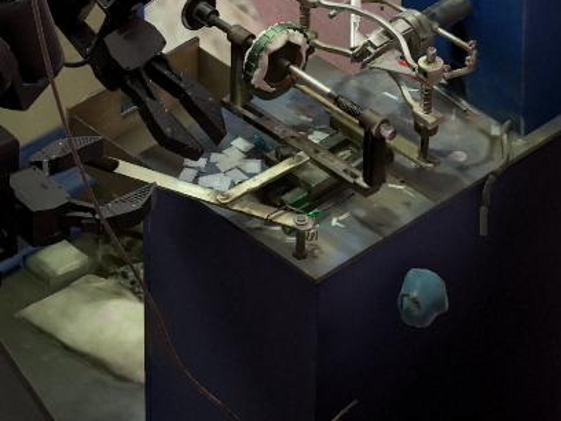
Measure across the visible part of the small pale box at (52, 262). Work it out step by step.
Real size ≈ 8.0 cm
Edge pixels: (31, 273), (78, 250)
Size in the image = √((78 - 31)² + (273 - 250)²) = 52 px
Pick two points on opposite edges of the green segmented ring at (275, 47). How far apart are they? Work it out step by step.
Real size ≈ 9.8 cm
Edge pixels: (254, 95), (295, 26)
Size in the image = √((295 - 254)² + (95 - 26)²) = 80 px
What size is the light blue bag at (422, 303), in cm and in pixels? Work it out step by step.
Real size ≈ 7.0 cm
Edge pixels: (422, 269), (422, 327)
Size in the image = 327 - 269 = 58 px
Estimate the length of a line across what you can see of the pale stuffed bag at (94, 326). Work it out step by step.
Real size ≈ 12.8 cm
Edge pixels: (78, 352), (122, 283)
Size in the image = √((122 - 78)² + (352 - 283)²) = 82 px
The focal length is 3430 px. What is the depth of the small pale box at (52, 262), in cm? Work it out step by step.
Depth = focal length · real size / size in the image = 3430 · 8.0 / 52 = 527.7 cm
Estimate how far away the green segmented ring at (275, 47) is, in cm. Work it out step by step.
Depth = focal length · real size / size in the image = 3430 · 9.8 / 80 = 420.2 cm
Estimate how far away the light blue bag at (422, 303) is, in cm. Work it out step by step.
Depth = focal length · real size / size in the image = 3430 · 7.0 / 58 = 414.0 cm
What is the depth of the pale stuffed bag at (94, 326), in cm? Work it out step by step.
Depth = focal length · real size / size in the image = 3430 · 12.8 / 82 = 535.4 cm
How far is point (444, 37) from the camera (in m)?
4.341
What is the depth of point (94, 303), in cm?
516.4
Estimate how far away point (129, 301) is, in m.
5.166
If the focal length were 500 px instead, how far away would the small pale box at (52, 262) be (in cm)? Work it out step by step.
Depth = focal length · real size / size in the image = 500 · 8.0 / 52 = 76.9 cm
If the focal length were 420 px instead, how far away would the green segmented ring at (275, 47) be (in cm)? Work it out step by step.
Depth = focal length · real size / size in the image = 420 · 9.8 / 80 = 51.5 cm
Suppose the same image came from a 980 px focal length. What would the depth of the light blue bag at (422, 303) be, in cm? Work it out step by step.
Depth = focal length · real size / size in the image = 980 · 7.0 / 58 = 118.3 cm
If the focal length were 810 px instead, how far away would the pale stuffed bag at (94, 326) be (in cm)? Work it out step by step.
Depth = focal length · real size / size in the image = 810 · 12.8 / 82 = 126.4 cm
